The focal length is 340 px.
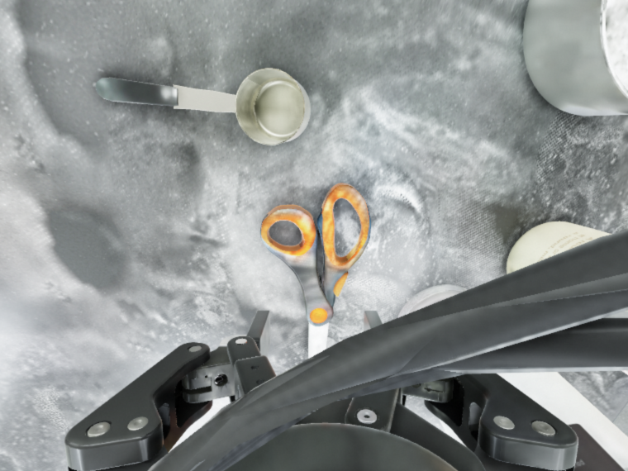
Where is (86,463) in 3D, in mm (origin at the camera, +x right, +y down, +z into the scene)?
(-60, 60, 89)

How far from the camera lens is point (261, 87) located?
0.215 meters

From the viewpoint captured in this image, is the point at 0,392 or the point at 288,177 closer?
the point at 288,177

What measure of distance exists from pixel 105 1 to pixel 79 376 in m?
0.272

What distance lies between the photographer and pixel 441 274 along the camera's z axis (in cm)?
27.8

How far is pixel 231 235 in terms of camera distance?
0.250 meters

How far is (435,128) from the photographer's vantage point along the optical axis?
23.9 cm

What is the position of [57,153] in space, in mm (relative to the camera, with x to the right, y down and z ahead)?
(-167, -53, 221)

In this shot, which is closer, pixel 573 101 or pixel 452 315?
pixel 452 315

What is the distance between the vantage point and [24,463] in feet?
0.985

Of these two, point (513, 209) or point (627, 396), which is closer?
point (513, 209)

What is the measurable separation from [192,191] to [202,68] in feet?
0.258

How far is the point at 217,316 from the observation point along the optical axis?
0.271m

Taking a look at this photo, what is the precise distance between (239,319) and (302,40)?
0.676 feet

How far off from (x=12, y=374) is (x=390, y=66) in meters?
0.368

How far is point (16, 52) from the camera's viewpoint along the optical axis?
0.658 feet

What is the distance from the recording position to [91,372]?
10.88 inches
